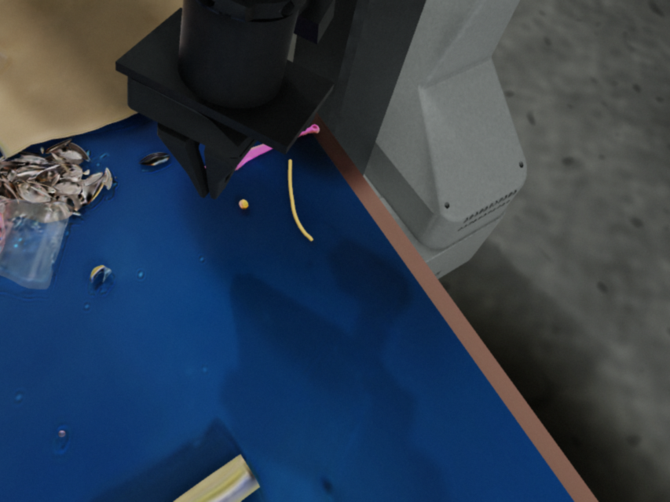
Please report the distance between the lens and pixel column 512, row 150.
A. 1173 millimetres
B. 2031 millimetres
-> A
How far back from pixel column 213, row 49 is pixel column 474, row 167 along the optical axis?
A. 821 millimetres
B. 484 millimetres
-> A
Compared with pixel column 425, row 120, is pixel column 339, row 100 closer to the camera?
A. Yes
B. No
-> A
